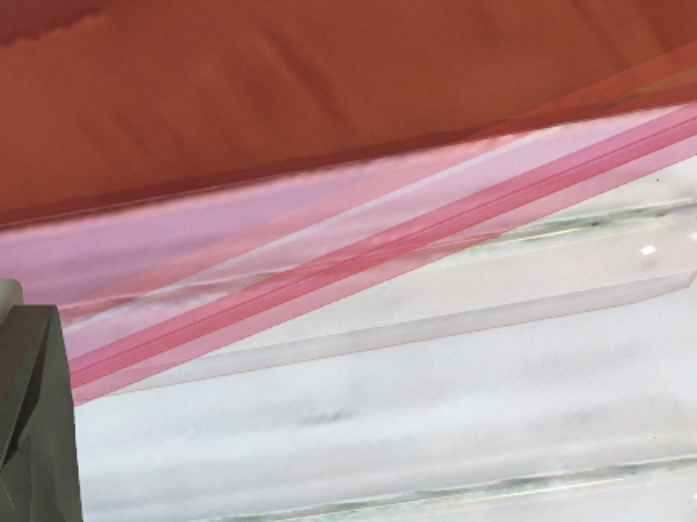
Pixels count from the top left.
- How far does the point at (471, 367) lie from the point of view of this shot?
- The camera is 21 cm from the point at (471, 367).
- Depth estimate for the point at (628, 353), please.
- I'd say 21 cm.
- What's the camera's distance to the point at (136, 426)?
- I'd say 22 cm.
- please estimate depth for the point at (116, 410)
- Roughly 22 cm from the viewpoint.
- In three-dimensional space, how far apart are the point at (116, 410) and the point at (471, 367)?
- 4 cm
